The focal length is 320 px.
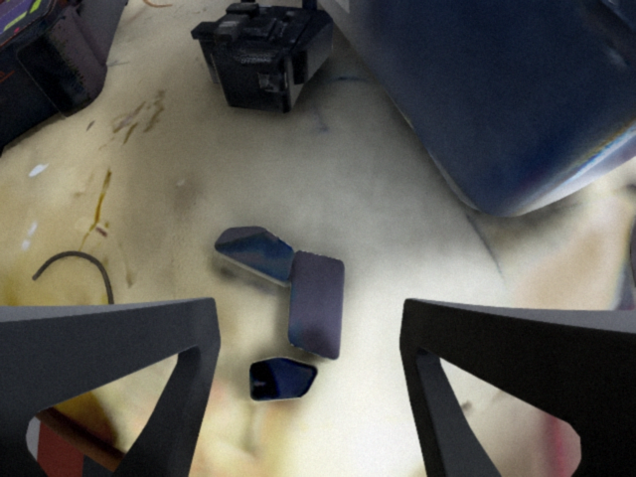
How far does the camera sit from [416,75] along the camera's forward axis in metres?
0.113

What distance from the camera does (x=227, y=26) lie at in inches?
4.63

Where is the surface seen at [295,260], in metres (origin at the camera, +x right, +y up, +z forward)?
(-0.008, -0.008, 0.111)

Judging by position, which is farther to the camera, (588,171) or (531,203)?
(531,203)

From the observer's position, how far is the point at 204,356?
2.59 inches

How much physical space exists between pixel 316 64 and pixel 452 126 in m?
0.072

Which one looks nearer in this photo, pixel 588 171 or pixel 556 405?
pixel 556 405

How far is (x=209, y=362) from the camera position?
69 mm

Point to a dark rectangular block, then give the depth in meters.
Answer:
(318, 299), 0.106 meters

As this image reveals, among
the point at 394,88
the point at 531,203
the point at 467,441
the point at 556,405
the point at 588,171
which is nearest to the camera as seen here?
the point at 556,405

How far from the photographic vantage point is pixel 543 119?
6.5 centimetres

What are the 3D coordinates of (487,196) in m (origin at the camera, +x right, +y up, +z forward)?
(0.066, 0.016, 0.111)

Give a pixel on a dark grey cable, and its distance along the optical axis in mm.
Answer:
(100, 268), 115 mm

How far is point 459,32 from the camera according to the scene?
0.076 meters

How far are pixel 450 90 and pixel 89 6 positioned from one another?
0.225 m

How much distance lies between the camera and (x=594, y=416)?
0.055ft

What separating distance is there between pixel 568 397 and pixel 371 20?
0.158 metres

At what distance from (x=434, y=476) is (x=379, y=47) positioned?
0.535 ft

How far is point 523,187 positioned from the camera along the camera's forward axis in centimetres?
9.4
